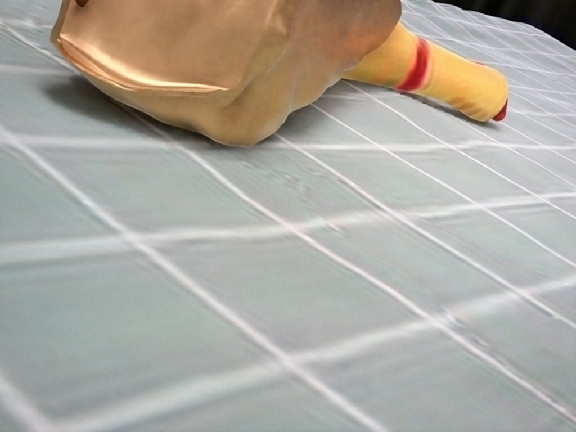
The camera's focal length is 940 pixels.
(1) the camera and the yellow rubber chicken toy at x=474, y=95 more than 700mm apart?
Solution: No.
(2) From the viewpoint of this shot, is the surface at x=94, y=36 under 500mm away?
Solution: Yes.
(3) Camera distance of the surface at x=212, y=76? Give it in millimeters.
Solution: 221mm.
